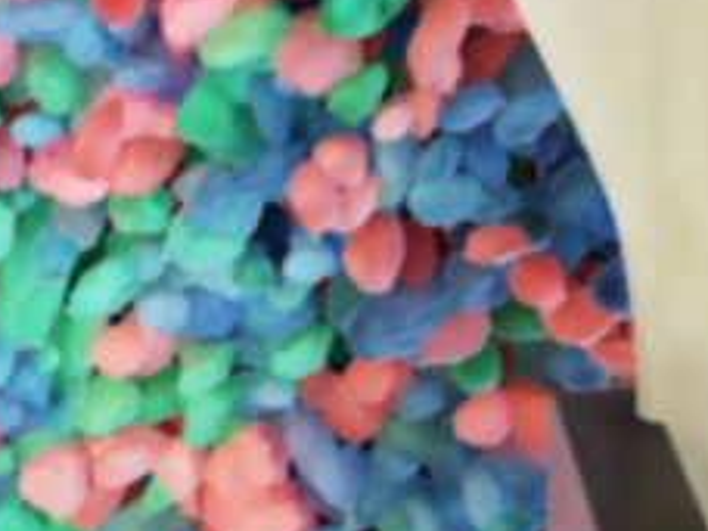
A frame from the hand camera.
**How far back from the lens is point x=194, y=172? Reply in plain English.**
Its depth is about 8.4 inches.

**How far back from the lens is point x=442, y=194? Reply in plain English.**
Its depth is about 8.4 inches.

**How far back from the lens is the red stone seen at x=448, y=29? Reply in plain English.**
Its depth is about 8.0 inches.

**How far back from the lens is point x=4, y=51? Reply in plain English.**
Its depth is about 8.2 inches.

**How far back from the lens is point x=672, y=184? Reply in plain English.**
Its depth is about 6.2 inches.

